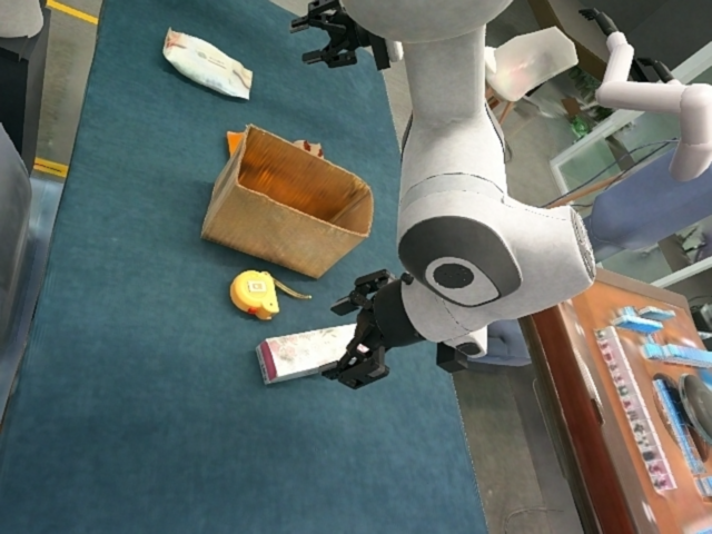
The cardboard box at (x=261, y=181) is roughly twenty-six centimetres across.
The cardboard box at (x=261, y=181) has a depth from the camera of eighty-three centimetres.
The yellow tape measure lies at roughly seventy-three centimetres from the camera.
